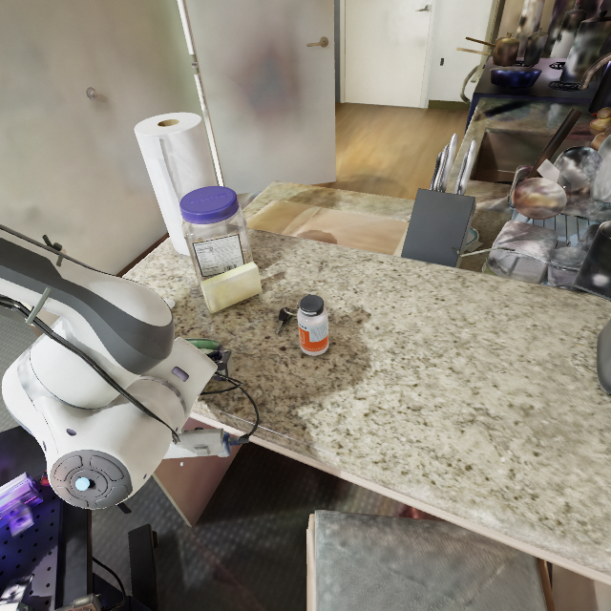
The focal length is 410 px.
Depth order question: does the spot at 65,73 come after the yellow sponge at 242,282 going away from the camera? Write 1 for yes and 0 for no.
1
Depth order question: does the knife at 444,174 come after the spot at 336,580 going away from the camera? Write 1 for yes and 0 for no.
1
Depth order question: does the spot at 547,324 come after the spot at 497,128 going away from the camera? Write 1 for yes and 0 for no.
0
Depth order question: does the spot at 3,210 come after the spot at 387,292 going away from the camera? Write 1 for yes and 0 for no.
1
